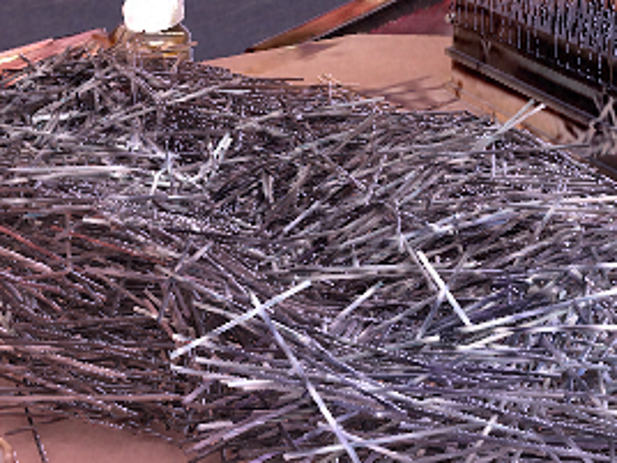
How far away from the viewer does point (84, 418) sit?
about 911 mm
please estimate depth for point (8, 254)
about 1023 mm
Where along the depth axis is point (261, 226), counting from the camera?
about 1070 mm
